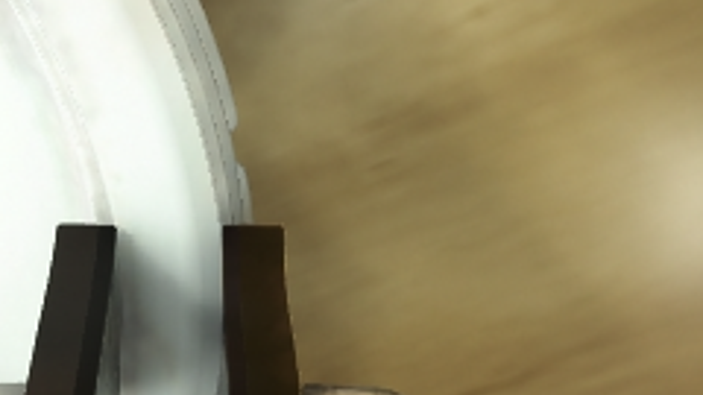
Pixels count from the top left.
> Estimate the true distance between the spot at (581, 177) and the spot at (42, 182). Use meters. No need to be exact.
0.09 m.
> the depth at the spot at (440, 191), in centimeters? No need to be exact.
24 cm.
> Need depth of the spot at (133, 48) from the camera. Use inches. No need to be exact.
6 in.
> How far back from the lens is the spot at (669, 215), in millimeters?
235 mm.
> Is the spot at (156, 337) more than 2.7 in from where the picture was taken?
Yes.
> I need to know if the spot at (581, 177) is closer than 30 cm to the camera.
Yes.
